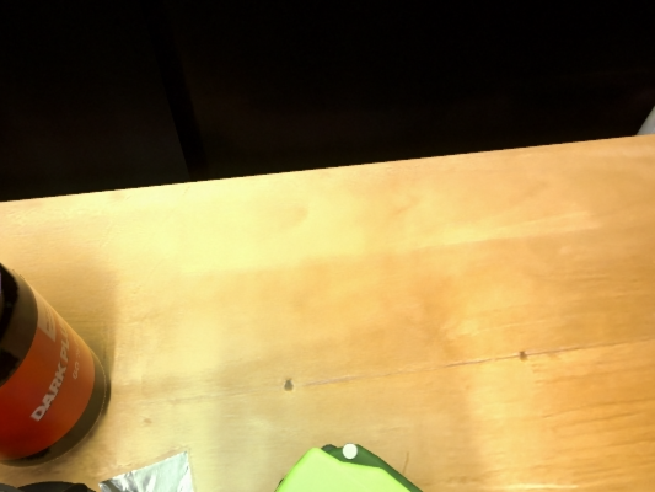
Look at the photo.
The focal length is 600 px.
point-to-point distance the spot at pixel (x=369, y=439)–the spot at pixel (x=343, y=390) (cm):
3.0
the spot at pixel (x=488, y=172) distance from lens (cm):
41.1
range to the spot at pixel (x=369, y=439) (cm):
31.9
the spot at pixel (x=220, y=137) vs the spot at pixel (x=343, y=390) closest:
spot at pixel (x=343, y=390)
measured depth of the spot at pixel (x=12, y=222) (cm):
39.3
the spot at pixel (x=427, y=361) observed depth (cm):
34.1
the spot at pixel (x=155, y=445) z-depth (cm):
31.8
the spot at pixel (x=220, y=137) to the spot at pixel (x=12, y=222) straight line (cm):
43.7
